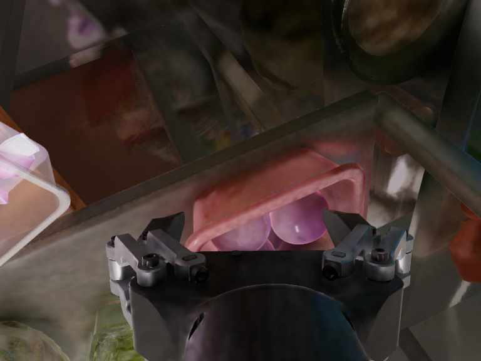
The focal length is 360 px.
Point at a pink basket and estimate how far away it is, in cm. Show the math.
Position in the image: (228, 209)
Edges: (192, 214), (365, 174)
Size in pixels = √((365 − 192)² + (214 − 174)²) = 178 px
Real size ≈ 18.4 cm
Depth = focal length × real size / size in pixels = 360 × 18.4 / 178 = 37.2 cm
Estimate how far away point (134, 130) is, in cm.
74.2
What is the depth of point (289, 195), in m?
0.350
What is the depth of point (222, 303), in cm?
9.3
